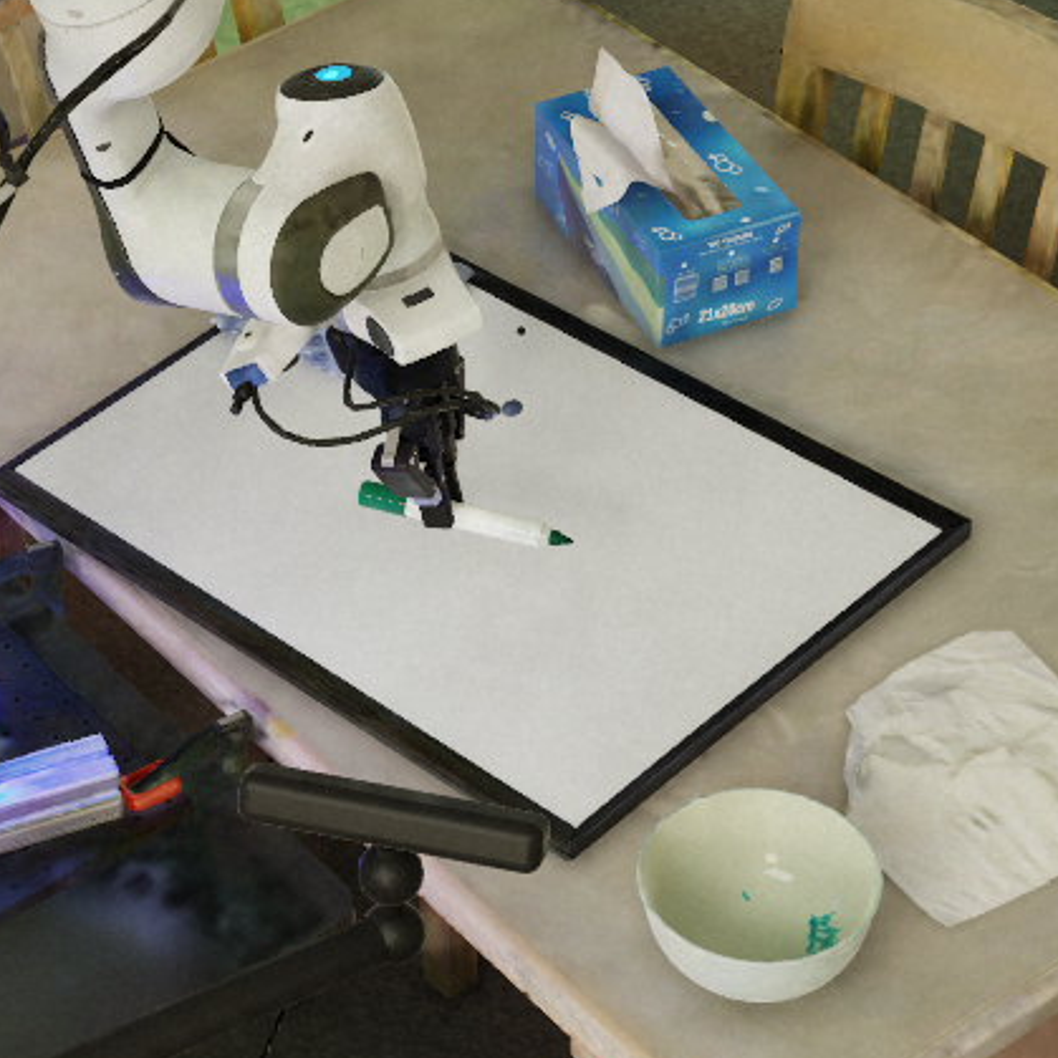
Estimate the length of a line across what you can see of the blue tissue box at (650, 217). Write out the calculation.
Real size ≈ 15.0 cm
Edges: (591, 266), (739, 144)
Apparent size = sqrt((739 - 591)^2 + (266 - 144)^2) = 192 px
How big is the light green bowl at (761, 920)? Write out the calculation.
Real size ≈ 15.2 cm
Edges: (646, 837), (860, 944)
Apparent size = sqrt((860 - 646)^2 + (944 - 837)^2) = 239 px
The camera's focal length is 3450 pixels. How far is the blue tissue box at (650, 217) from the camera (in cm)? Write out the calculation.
Depth = focal length * real size / apparent size = 3450 * 15.0 / 192 = 269.5 cm
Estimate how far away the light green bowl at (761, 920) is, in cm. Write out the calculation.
Depth = focal length * real size / apparent size = 3450 * 15.2 / 239 = 219.4 cm
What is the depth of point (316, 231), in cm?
218.4
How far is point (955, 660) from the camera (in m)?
2.388
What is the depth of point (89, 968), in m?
2.300
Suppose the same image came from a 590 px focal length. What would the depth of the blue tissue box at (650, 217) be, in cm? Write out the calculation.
Depth = focal length * real size / apparent size = 590 * 15.0 / 192 = 46.1 cm
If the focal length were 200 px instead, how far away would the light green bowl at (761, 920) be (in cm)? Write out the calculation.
Depth = focal length * real size / apparent size = 200 * 15.2 / 239 = 12.7 cm
